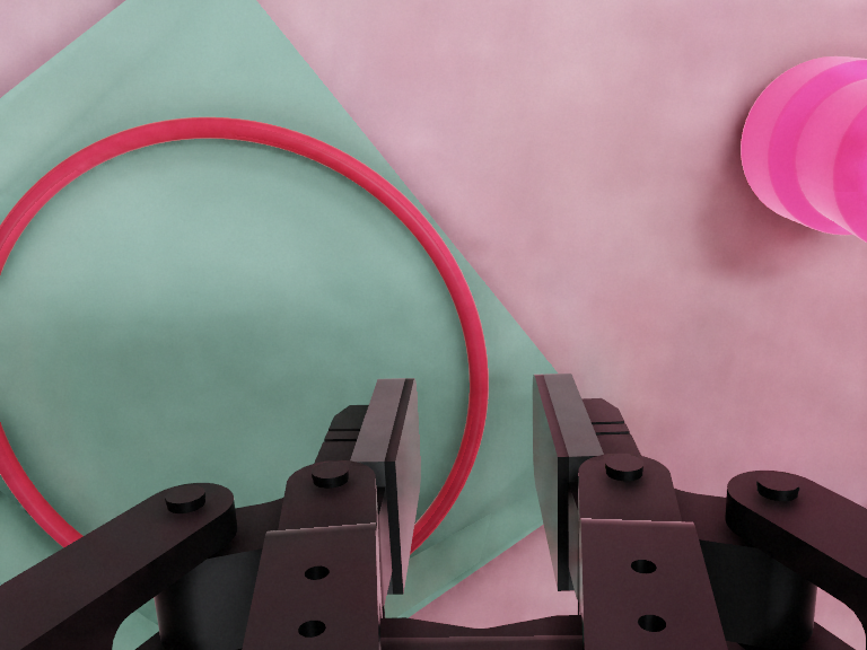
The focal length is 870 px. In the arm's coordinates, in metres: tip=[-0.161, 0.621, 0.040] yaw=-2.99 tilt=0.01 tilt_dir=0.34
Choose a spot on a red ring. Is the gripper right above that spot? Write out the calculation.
Red ring: at (478, 343)
Spot straight below the gripper: (475, 374)
Error right in the picture ≈ 0.001 m
Error up in the picture ≈ 0.007 m
Picture right, in the arm's axes = (cos(yaw), sin(yaw)) = (cos(-2.99), sin(-2.99)) = (-0.989, -0.151)
Picture up, in the arm's axes = (-sin(yaw), cos(yaw)) = (0.151, -0.989)
Move = error right × picture right + error up × picture up = 0.001 × (-0.989, -0.151) + 0.007 × (0.151, -0.989) = (0.000, -0.007) m
Goal = tip + move = (-0.161, 0.621) + (0.000, -0.007) = (-0.161, 0.614) m
Length of the move = √(0.000² + (-0.007)²) = 0.007 m
Lined up (within 0.02 m)? 0.007 < 0.02, so yes
